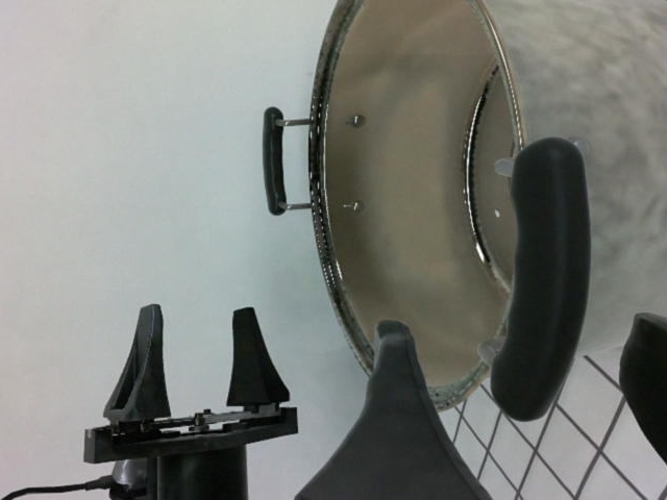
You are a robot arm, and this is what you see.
[INFO] closer: the surface at (66, 354) or the surface at (44, 115): The surface at (44, 115).
[INFO] camera depth of the surface at (132, 2): 37 cm.
[INFO] depth to the surface at (384, 402): 8 cm.
[INFO] camera proximity the surface at (38, 465) vs the surface at (561, 400): The surface at (561, 400).
[INFO] distance the surface at (38, 465) to the surface at (384, 402): 57 cm.
[INFO] range to the surface at (127, 10): 37 cm.
[INFO] line length the surface at (561, 400) to the surface at (132, 2): 40 cm.
